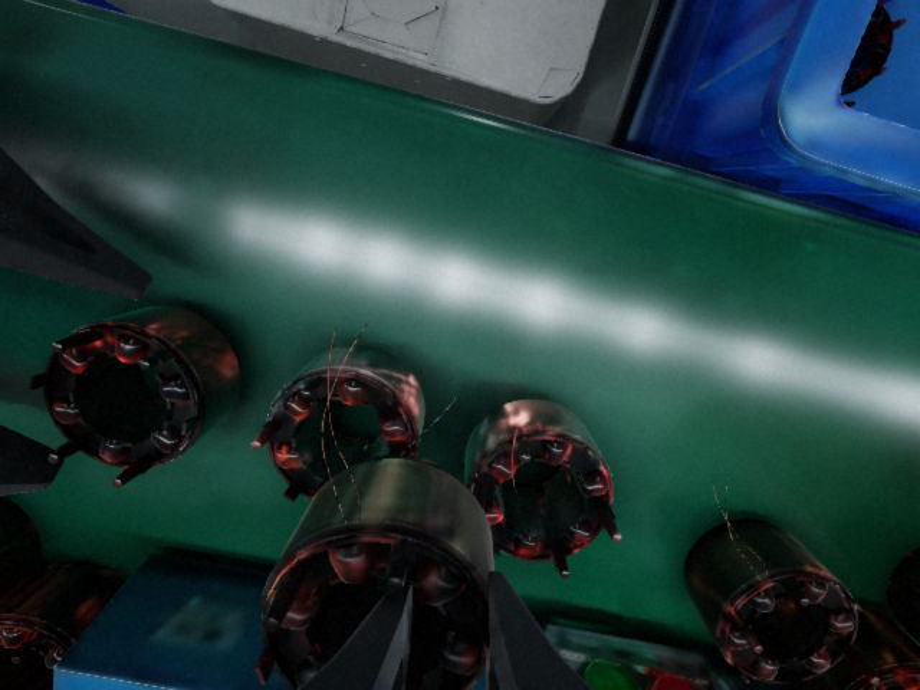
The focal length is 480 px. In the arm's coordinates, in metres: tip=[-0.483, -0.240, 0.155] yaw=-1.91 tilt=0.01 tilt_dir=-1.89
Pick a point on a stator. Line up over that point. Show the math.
Stator: at (572, 521)
Where the gripper would land: (454, 432)
Error right in the image ≈ 0.040 m
Error up in the image ≈ -0.015 m
Image right, in the arm's axes = (cos(yaw), sin(yaw)) = (cos(-1.91), sin(-1.91)) = (-0.333, -0.943)
Image up, in the arm's axes = (-sin(yaw), cos(yaw)) = (0.943, -0.333)
Move = error right · image right + error up · image up = 0.040 · (-0.333, -0.943) + (-0.015) · (0.943, -0.333) = (-0.027, -0.033) m
Goal = tip + move = (-0.483, -0.240) + (-0.027, -0.033) = (-0.510, -0.273) m
Length of the move = √((-0.027)² + (-0.033)²) = 0.043 m
Already lined up (within 0.02 m)? 0.043 ≥ 0.02, so no
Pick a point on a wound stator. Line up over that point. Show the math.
Wound stator: at (791, 614)
Where the gripper would land: (454, 432)
Error right in the image ≈ 0.134 m
Error up in the image ≈ -0.063 m
Image right, in the arm's axes = (cos(yaw), sin(yaw)) = (cos(-1.91), sin(-1.91)) = (-0.333, -0.943)
Image up, in the arm's axes = (-sin(yaw), cos(yaw)) = (0.943, -0.333)
Move = error right · image right + error up · image up = 0.134 · (-0.333, -0.943) + (-0.063) · (0.943, -0.333) = (-0.104, -0.105) m
Goal = tip + move = (-0.483, -0.240) + (-0.104, -0.105) = (-0.587, -0.345) m
Length of the move = √((-0.104)² + (-0.105)²) = 0.148 m
Already lined up (within 0.02 m)? 0.148 ≥ 0.02, so no
